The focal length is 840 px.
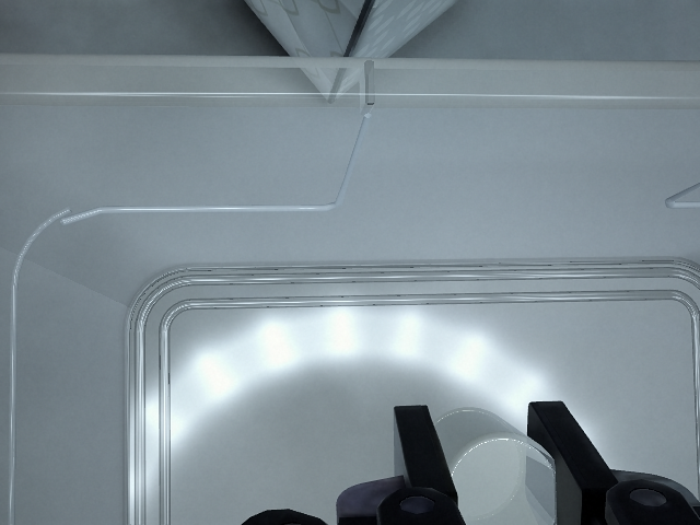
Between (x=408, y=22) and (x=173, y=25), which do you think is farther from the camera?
(x=173, y=25)

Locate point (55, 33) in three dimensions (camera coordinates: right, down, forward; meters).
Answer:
(-0.075, -0.058, 0.213)

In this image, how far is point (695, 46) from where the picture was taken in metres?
0.230

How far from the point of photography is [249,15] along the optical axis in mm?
218

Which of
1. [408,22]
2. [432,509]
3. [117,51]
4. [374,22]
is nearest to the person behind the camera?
[432,509]

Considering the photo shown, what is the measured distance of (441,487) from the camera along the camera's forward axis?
0.435 feet

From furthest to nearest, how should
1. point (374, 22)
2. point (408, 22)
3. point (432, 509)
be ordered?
1. point (408, 22)
2. point (374, 22)
3. point (432, 509)

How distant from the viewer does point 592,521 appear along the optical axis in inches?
5.17

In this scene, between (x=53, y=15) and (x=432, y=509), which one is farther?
(x=53, y=15)

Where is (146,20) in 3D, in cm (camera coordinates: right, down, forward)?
(-5.2, -6.2, 21.6)

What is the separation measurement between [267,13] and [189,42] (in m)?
0.024

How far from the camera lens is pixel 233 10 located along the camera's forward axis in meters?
0.218

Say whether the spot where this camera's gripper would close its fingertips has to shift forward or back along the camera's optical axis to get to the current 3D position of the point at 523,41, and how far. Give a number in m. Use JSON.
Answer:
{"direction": "forward", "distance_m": 0.056}

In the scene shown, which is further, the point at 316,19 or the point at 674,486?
the point at 316,19

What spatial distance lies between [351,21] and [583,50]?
0.093 m

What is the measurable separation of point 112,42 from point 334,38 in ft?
0.230

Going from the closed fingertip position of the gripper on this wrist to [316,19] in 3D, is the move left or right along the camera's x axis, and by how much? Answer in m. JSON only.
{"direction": "left", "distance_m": 0.033}

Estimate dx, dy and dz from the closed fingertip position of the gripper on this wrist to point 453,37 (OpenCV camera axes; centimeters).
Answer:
(0.2, -9.8, 5.4)

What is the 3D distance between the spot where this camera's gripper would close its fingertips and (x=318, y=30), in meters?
0.094

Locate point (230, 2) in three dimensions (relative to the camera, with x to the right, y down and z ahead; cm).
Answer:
(-3.1, -6.8, 21.8)

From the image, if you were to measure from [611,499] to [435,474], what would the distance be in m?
0.028

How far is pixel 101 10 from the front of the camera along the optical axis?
8.45 inches

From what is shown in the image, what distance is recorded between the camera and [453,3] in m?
0.220

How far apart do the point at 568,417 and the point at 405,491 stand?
0.046 meters

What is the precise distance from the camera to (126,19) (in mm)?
215

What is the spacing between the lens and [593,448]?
0.476 ft
